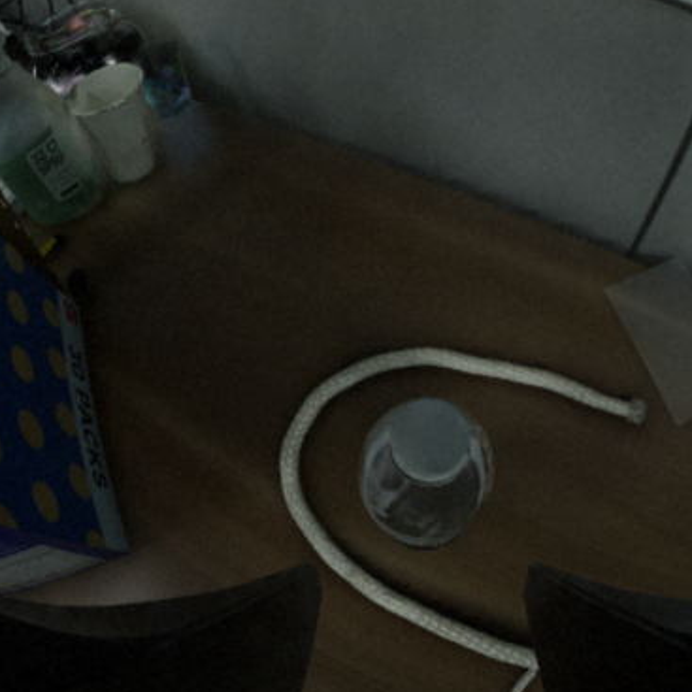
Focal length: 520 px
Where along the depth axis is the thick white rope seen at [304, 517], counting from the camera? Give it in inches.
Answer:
13.9 inches, roughly.
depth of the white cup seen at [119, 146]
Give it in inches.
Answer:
Approximately 18.8 inches.
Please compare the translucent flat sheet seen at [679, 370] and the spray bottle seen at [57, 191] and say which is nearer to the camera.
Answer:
The translucent flat sheet is closer.
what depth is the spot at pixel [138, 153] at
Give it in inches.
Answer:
The spot at pixel [138, 153] sits about 19.7 inches away.
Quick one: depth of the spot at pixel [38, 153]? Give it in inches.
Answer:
16.9 inches.
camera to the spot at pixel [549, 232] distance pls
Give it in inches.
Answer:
Its depth is about 17.2 inches.
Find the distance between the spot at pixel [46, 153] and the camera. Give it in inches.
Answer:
The spot at pixel [46, 153] sits about 17.1 inches away.
